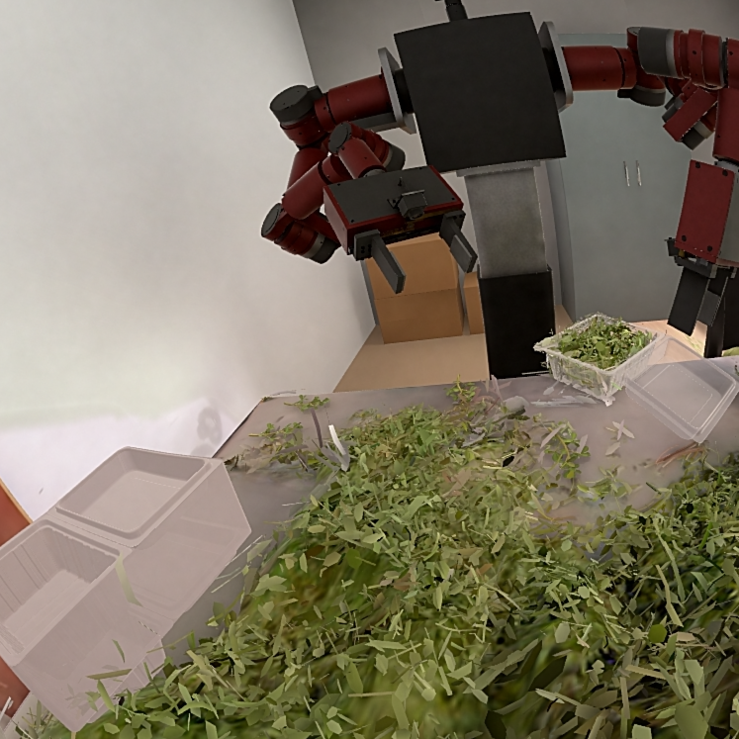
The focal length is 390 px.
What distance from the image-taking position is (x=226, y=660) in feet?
0.624

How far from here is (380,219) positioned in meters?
0.414

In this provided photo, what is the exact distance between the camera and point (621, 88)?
1.908 ft

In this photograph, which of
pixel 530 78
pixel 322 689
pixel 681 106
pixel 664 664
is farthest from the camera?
pixel 530 78

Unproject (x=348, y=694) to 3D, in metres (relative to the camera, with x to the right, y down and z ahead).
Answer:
(-0.010, 0.160, 0.148)

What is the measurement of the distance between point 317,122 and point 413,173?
47.3 cm

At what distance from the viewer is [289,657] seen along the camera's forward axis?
0.170 meters

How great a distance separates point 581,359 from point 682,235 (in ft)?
0.570

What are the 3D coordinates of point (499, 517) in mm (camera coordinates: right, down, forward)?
(98, 112, 273)

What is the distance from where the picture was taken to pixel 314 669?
18.0 centimetres

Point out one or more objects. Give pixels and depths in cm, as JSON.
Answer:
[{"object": "clear plastic container", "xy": [673, 388], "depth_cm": 32.2}]

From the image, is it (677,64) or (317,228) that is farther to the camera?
(317,228)

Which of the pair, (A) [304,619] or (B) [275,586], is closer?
(A) [304,619]

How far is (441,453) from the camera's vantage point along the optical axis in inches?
14.27

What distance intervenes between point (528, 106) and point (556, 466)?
67.2 cm

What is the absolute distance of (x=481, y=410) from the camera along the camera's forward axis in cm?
40.7

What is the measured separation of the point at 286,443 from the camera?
1.413ft

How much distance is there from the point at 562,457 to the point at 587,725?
25.1 cm
